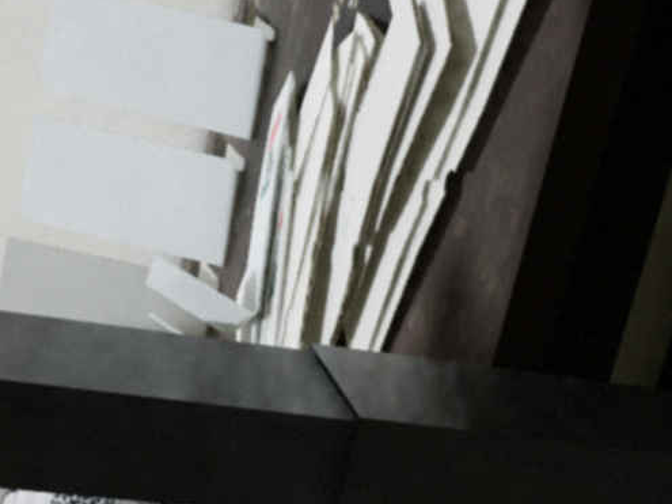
Relative to the camera, the point at <596, 296> sits at a depth of 83 cm.
From where the picture was taken, the point at <197, 38> is about 130 cm away.
Seen from the camera, of the white qr stand seen at <121, 177> and the point at <538, 309> the further one is the white qr stand seen at <121, 177>.
The point at <661, 56> sits 79 cm from the camera.
The camera sees the point at <469, 76> at a depth of 82 cm.
